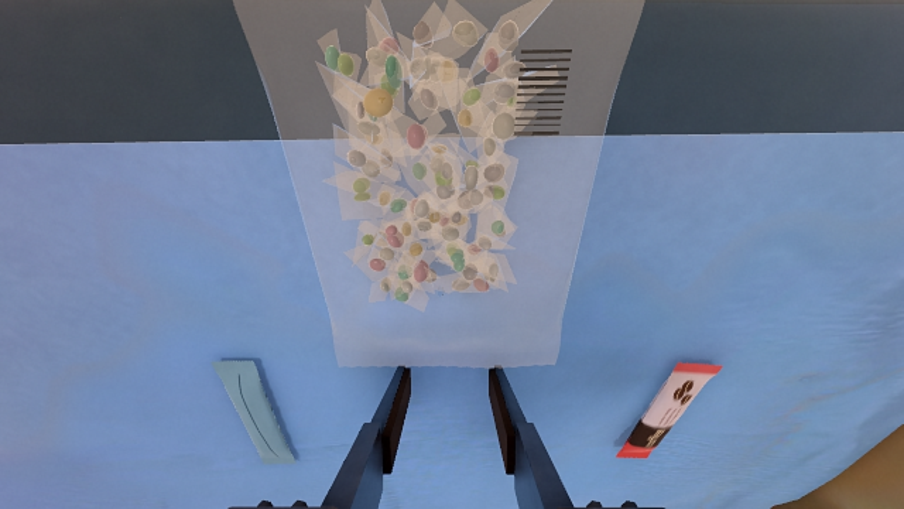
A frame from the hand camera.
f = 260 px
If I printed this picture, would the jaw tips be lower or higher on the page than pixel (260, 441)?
Higher
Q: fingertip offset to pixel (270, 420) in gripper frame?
Left: 10.4 cm, down: 3.1 cm and forward: 1.0 cm
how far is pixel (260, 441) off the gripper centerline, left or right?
Left: 11.5 cm
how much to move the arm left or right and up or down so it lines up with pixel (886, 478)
Right: 27.8 cm and down: 7.8 cm
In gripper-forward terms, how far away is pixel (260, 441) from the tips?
Approx. 1.5 cm
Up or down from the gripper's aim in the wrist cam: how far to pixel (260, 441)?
Down: 4.8 cm
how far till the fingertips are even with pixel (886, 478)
Approx. 2.0 cm
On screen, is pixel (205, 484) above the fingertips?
No
